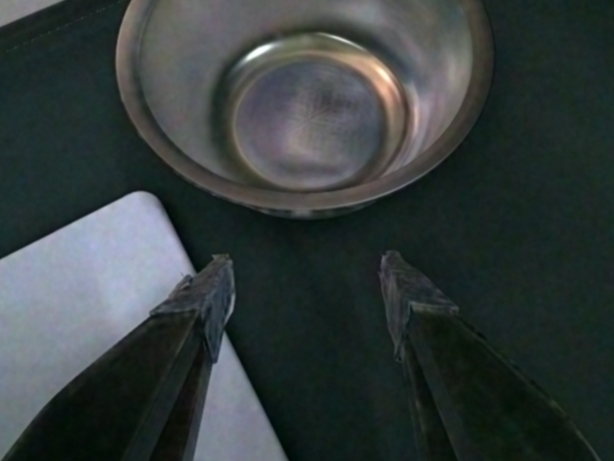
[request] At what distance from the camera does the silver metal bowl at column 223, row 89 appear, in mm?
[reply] Maybe 198 mm.
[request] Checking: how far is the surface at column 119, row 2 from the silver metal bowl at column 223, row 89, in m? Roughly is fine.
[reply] I'd say 0.08 m.
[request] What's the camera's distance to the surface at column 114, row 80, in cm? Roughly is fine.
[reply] The surface at column 114, row 80 sits about 21 cm away.
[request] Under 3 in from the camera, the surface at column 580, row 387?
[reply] No
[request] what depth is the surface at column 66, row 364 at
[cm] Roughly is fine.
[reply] The depth is 16 cm.
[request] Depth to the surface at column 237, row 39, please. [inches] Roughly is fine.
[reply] Around 8 in.
